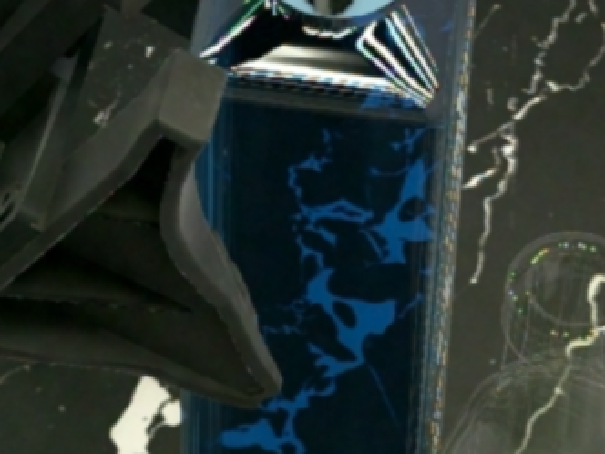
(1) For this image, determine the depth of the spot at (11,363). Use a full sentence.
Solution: From the viewpoint of this photo, the spot at (11,363) is 1.23 m away.
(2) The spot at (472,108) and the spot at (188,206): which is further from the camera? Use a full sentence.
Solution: As for the spot at (472,108) and the spot at (188,206), the farther away is the spot at (472,108).
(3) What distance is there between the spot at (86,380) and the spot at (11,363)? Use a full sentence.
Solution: A straight line from the spot at (86,380) to the spot at (11,363) would be 0.02 m long.
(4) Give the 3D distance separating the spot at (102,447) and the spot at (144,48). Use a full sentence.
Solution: A string stretched from the spot at (102,447) to the spot at (144,48) would measure 0.15 m.
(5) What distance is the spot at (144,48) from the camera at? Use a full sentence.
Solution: Seen from the camera, the spot at (144,48) lies at a depth of 1.30 m.
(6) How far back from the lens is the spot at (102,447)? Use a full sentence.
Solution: Measured from the camera, the spot at (102,447) is 1.21 m away.
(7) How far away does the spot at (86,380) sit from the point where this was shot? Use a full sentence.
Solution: The distance between the camera and the spot at (86,380) comes out to 1.22 m.
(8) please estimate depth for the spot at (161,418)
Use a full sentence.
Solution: The depth of the spot at (161,418) is 1.22 m.
